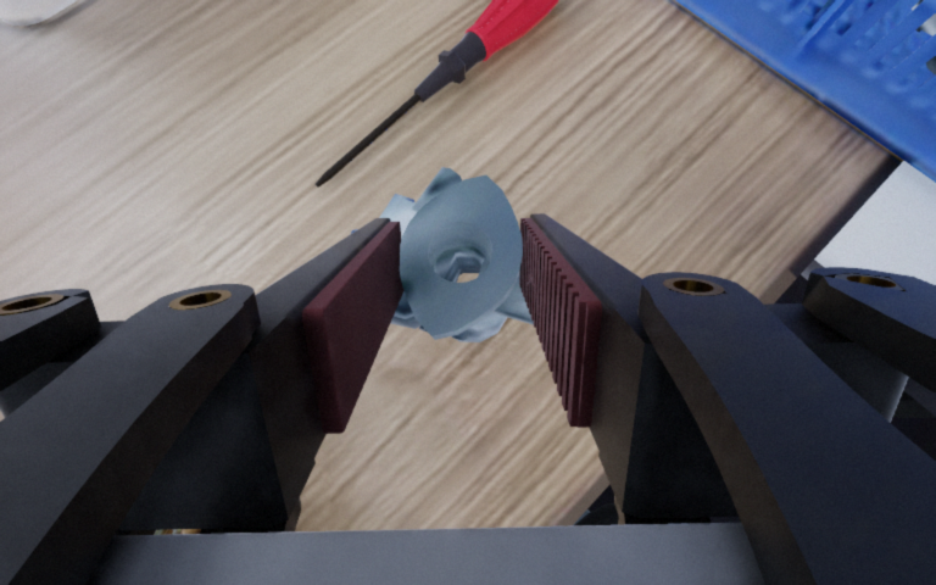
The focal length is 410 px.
Would the gripper still be short of the red handled screwdriver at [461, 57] after advancing 30cm in the direction it points? Reply YES or NO. Answer: NO
In the gripper's own coordinates, how far up or down is the red handled screwdriver from its approach axis? Answer: 7.7cm up
